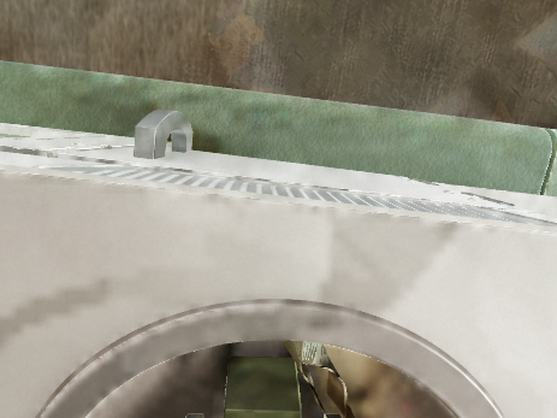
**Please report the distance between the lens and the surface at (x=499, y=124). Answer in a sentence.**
It's about 54.0 cm away.

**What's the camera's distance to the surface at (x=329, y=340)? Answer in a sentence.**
It's about 11.2 cm away.

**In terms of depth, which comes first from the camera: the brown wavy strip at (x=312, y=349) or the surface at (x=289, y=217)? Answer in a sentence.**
I'd say the surface at (x=289, y=217).

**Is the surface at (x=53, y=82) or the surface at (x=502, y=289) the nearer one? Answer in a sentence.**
The surface at (x=502, y=289) is the nearer one.

